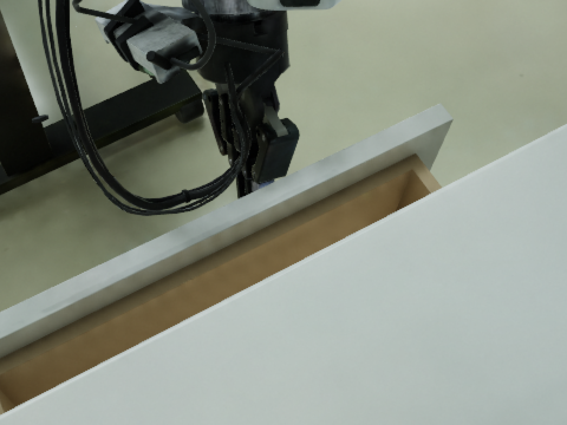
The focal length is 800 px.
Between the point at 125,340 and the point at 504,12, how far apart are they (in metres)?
1.20

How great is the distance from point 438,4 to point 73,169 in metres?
0.78

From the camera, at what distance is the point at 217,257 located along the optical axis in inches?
24.49

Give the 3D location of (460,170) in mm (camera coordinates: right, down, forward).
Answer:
(308, -73, 1396)

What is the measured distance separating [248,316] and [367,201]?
1.109ft

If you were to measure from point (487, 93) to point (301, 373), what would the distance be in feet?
4.02

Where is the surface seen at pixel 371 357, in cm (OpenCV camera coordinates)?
(3.9, 6.4, 35.2)

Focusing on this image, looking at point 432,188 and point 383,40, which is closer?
point 432,188

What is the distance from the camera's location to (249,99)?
0.62 meters

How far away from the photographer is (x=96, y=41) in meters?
1.47

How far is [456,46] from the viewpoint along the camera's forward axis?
1.53 meters

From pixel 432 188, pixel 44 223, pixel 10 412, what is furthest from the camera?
pixel 44 223

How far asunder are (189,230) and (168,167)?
0.78 m

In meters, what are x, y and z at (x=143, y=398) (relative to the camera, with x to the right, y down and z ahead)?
(-0.059, 0.079, 0.336)

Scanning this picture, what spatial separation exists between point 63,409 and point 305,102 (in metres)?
1.15

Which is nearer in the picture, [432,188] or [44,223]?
[432,188]

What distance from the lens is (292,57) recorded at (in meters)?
1.49

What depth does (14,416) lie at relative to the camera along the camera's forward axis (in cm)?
32.9

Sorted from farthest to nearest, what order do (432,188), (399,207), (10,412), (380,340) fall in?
(399,207), (432,188), (380,340), (10,412)

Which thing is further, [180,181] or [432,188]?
[180,181]

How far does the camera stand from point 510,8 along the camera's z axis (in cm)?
158.0

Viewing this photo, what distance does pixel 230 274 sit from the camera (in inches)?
25.50

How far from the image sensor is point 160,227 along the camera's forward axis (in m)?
1.30
